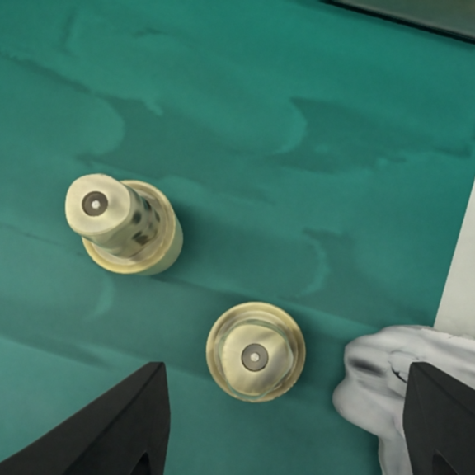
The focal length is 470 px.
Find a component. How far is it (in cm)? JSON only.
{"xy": [251, 368], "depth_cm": 8.5}
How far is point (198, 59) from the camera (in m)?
0.139
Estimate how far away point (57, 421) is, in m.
0.121
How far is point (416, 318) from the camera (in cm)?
12.7
